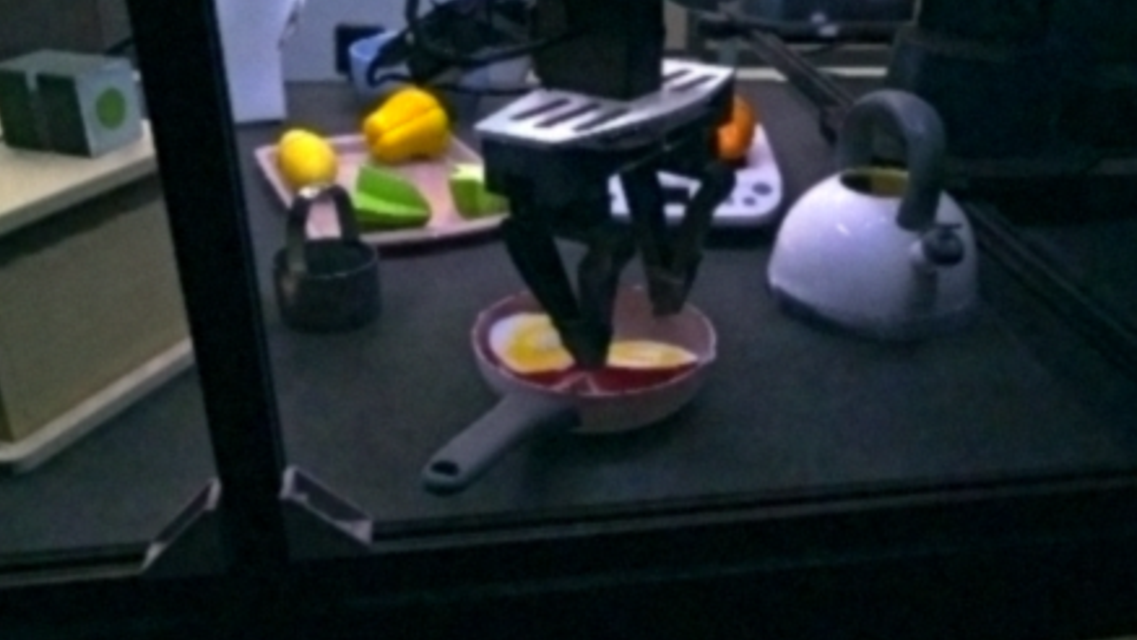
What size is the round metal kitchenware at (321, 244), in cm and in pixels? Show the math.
Actual size ≈ 8.0 cm
Edge pixels: (312, 182), (334, 332)
Size in the image = √((334 − 312)² + (332 − 182)²) = 152 px
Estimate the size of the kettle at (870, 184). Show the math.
Actual size ≈ 14.0 cm
Edge pixels: (870, 94), (870, 340)
Size in the image = 340 − 94 = 246 px
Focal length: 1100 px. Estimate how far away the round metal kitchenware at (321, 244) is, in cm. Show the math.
Distance = focal length × actual size ÷ size in the image = 1100 × 8.0 ÷ 152 = 57.9 cm
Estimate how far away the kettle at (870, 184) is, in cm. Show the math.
Distance = focal length × actual size ÷ size in the image = 1100 × 14.0 ÷ 246 = 62.6 cm
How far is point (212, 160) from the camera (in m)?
0.32
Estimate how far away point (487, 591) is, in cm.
41.5
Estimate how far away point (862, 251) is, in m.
0.60
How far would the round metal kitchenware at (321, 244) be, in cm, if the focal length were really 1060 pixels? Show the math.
Distance = focal length × actual size ÷ size in the image = 1060 × 8.0 ÷ 152 = 55.8 cm
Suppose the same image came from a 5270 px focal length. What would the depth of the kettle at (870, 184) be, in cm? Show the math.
Distance = focal length × actual size ÷ size in the image = 5270 × 14.0 ÷ 246 = 299.9 cm
